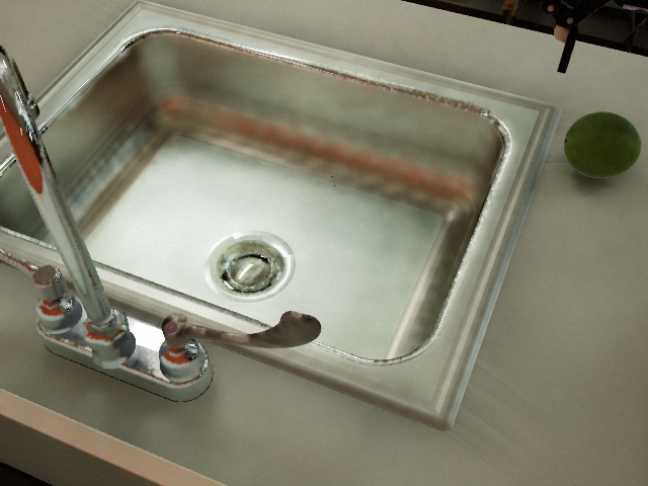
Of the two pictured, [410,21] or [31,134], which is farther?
[410,21]

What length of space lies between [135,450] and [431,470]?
0.666ft

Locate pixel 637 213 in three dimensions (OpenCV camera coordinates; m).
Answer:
(0.268, -0.026, 0.638)

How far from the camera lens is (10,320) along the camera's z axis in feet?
1.89

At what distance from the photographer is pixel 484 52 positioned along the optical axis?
78.1cm

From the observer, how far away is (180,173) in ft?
2.71

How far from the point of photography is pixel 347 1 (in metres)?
0.84

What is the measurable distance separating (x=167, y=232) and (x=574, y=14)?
439 millimetres

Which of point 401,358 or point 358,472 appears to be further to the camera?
point 401,358

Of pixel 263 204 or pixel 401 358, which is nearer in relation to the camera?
pixel 401 358

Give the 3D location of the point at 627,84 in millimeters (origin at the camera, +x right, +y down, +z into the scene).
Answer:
(303, -158, 745)

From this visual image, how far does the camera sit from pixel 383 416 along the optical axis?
1.714ft

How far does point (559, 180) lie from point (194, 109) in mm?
428

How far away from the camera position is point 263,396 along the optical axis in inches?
21.01

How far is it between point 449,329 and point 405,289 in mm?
162

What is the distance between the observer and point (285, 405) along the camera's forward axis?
0.53m

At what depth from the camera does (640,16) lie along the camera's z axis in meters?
0.86

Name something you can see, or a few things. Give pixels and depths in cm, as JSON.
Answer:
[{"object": "green lime", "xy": [608, 146], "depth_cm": 62.2}, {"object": "faucet handle", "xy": [302, 327], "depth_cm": 45.6}, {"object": "faucet spout", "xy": [30, 153], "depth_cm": 38.9}]
